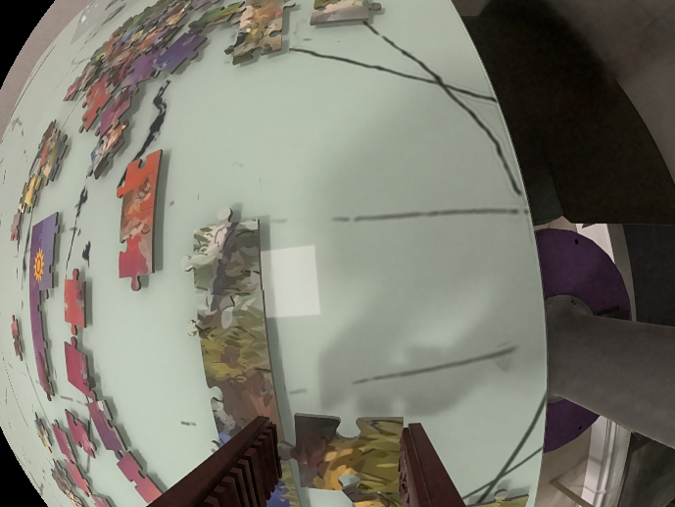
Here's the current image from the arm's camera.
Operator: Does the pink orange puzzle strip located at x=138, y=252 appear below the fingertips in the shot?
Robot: No
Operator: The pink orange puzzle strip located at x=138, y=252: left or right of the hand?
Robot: Left
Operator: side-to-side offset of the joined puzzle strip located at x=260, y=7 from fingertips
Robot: Left: 6.0 centimeters
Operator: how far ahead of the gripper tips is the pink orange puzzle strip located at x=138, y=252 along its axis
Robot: About 2.2 centimeters
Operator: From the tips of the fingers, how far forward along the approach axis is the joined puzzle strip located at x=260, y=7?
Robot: About 1.8 centimeters
